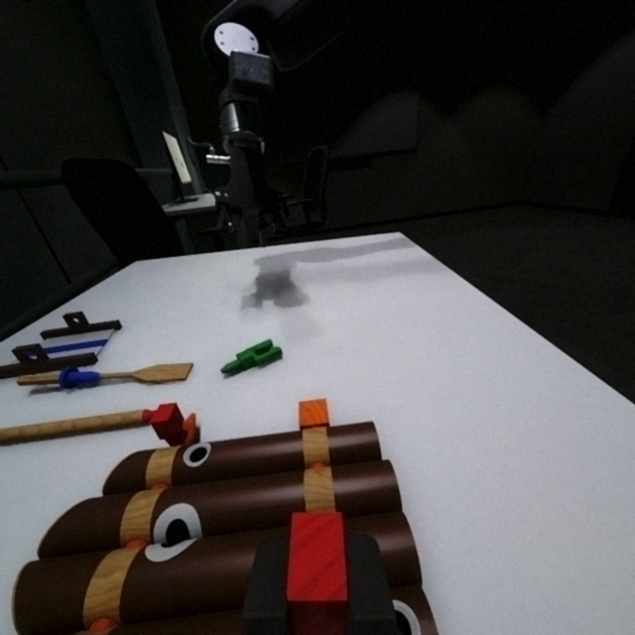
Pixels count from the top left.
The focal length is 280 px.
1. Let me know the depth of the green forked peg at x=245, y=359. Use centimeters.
Approx. 29.4 cm
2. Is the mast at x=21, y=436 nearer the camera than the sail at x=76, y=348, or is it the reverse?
The mast
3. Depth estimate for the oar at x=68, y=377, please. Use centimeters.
Approx. 29.4 cm
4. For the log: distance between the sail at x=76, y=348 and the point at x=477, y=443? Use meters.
Approx. 0.460 m
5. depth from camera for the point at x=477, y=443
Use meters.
Approx. 0.202 m
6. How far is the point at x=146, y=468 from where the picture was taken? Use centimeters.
Approx. 18.0 cm
